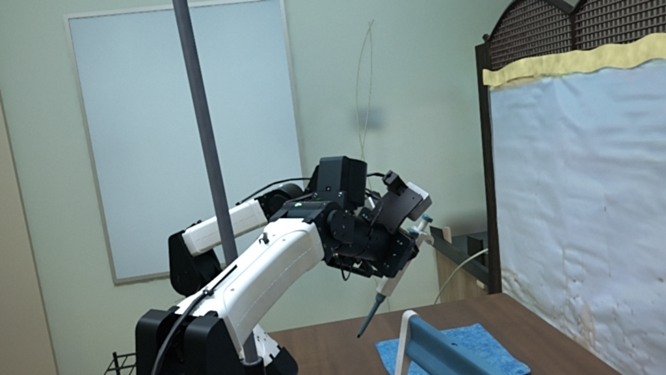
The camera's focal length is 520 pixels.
Estimate the camera's range to pixel (x=241, y=248). I need it in meters. 2.42 m
If I drew a straight line from pixel (x=456, y=89) to pixel (x=405, y=174), how long would it be? I need it in meters. 0.47 m
Give the depth of pixel (x=170, y=88) relative to the camera. I need it in meters. 2.29 m
quick check: pixel (x=627, y=261) or pixel (x=253, y=97) closer to cam? Pixel (x=627, y=261)
Pixel (x=456, y=89) — depth? I need it in meters. 2.48 m
Give me the depth of pixel (x=405, y=174). I need it in meters. 2.49 m
